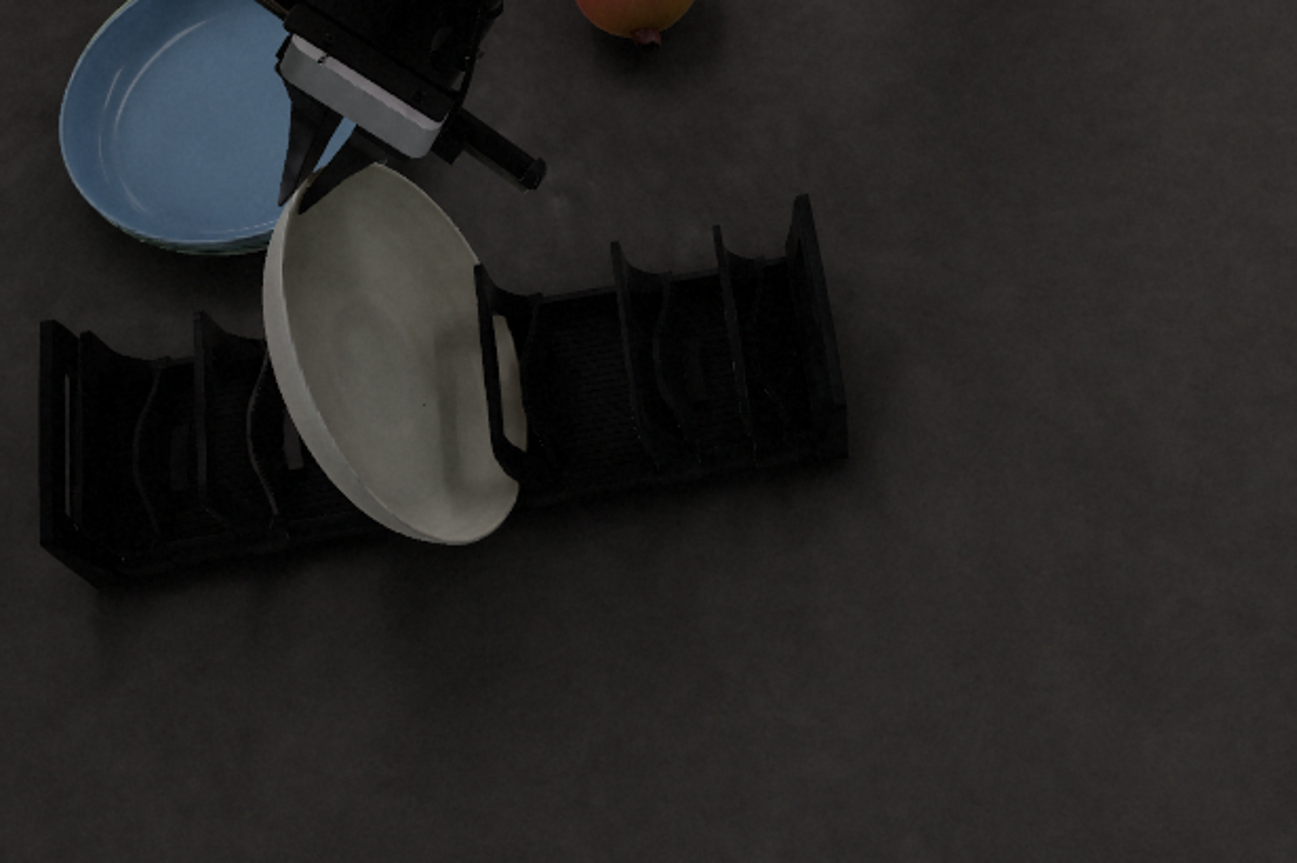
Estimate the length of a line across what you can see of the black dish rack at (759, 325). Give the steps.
Physical size ~ 17.7 cm
Edge pixels: (484, 384), (833, 325)
Size in the image = sqrt((833 - 484)**2 + (384 - 325)**2) = 354 px
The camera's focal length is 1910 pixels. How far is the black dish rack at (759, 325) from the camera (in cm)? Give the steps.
Distance from the camera = focal length * physical size / size in the image = 1910 * 17.7 / 354 = 95.5 cm
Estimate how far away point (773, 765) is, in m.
0.94
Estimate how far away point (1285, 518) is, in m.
0.99
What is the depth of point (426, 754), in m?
0.95
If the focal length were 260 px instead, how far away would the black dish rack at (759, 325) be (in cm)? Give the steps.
Distance from the camera = focal length * physical size / size in the image = 260 * 17.7 / 354 = 13.0 cm
